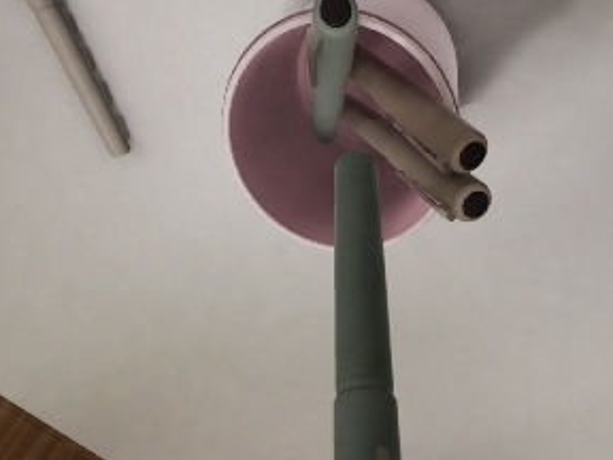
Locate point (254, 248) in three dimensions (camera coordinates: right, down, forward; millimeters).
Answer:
(-33, 15, 365)

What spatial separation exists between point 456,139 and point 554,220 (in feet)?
0.533

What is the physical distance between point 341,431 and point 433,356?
28.4cm

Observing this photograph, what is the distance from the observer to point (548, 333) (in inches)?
13.46

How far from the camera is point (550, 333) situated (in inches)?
13.44

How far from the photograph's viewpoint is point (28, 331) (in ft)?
1.508

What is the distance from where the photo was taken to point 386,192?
272 millimetres

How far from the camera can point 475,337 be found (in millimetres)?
357

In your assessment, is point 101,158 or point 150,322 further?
point 150,322

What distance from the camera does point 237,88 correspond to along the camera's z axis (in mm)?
219

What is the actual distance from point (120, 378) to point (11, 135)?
20.6cm

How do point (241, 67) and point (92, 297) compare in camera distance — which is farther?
point (92, 297)

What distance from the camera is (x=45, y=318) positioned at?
44.7cm

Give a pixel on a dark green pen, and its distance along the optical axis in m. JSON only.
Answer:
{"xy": [356, 256], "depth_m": 0.137}

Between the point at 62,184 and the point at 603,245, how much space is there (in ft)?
1.098

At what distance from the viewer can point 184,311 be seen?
0.409 metres

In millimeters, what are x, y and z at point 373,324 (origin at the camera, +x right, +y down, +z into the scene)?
(16, 22, 123)

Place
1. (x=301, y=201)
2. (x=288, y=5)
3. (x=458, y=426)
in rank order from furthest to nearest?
(x=458, y=426) → (x=288, y=5) → (x=301, y=201)
